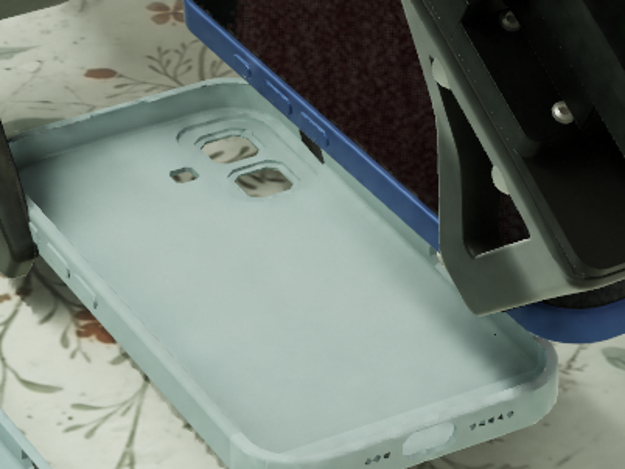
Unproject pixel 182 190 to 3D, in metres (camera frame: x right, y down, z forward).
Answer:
(-0.030, -0.010, 0.825)

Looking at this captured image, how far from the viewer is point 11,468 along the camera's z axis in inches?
30.23

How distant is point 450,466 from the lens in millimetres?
767

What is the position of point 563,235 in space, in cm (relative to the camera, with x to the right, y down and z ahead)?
(3.9, 0.0, 55.3)

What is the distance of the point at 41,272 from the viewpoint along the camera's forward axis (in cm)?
83.8

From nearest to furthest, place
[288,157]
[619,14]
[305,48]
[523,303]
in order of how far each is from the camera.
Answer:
1. [619,14]
2. [523,303]
3. [305,48]
4. [288,157]

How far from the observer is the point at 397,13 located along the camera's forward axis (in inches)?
27.91

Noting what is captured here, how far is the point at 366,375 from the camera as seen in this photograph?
0.760 metres

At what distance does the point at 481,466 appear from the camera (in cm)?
76.7

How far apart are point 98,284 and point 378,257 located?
6.6 centimetres

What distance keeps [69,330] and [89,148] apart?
4.9cm

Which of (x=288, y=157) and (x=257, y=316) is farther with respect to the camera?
(x=288, y=157)

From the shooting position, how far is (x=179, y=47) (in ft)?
3.036

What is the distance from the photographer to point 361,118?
676 mm

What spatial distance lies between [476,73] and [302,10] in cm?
15.4

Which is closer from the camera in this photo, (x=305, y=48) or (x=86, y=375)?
(x=305, y=48)

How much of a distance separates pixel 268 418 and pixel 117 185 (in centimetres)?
10.2

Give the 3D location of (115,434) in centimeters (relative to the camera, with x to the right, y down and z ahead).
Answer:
(-4.3, 4.4, 78.2)

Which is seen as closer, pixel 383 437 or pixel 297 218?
pixel 383 437

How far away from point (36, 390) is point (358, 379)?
0.082 meters

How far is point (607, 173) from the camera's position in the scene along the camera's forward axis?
0.560 metres

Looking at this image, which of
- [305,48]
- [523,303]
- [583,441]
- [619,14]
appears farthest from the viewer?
[583,441]

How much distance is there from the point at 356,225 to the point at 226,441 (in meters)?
0.096
